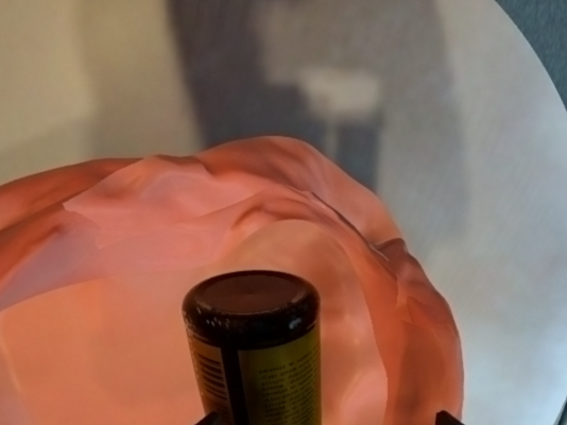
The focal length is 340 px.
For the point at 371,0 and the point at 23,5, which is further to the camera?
the point at 371,0

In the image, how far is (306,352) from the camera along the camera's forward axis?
10.3cm

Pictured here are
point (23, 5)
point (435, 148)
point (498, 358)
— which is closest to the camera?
point (23, 5)

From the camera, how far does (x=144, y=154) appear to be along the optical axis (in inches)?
4.89

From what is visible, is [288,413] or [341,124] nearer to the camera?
[288,413]

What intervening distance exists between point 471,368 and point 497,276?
7.3cm

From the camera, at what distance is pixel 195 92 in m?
0.126

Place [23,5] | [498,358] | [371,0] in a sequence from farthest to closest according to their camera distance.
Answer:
[498,358]
[371,0]
[23,5]

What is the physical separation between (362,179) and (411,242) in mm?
45

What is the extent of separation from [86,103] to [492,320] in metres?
0.269

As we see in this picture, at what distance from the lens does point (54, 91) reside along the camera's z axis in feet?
0.357

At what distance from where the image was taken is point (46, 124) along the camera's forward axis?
0.110 metres

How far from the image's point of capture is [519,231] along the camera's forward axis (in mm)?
195

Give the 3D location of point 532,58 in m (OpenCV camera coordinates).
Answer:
(0.172, -0.112, 0.177)

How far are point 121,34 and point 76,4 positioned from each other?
0.027 metres

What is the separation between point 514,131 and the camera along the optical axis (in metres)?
0.179

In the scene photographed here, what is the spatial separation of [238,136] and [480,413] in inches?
11.42

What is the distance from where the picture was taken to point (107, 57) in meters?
0.113

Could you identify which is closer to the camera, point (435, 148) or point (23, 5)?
point (23, 5)

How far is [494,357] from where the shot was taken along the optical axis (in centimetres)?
21.1

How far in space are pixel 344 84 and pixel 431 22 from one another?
2.68 inches

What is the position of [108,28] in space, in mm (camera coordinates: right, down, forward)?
(-72, -73, 111)

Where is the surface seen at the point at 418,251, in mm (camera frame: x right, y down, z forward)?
(71, 20, 169)
